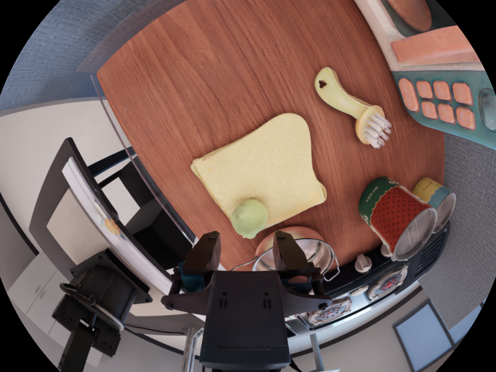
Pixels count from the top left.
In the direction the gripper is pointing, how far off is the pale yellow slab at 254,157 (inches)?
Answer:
Approximately 1.8 in.
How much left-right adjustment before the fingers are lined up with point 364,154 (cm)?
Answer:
My estimate is 12.9 cm right.
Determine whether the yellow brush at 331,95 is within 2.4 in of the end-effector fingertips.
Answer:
no
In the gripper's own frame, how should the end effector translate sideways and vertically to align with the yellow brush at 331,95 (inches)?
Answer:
It's 3.0 in right and 4.6 in up in the gripper's frame.
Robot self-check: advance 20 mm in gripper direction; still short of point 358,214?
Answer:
yes
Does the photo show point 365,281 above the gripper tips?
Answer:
No.
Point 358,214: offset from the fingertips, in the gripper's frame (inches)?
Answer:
The fingertips will meet point 358,214 after a gripper-frame move of 5.6 in right, 0.7 in down and 2.2 in forward.
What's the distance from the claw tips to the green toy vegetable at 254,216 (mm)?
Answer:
Looks like 22 mm.
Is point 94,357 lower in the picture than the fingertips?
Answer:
Yes.
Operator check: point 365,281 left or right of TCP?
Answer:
Looks like right.
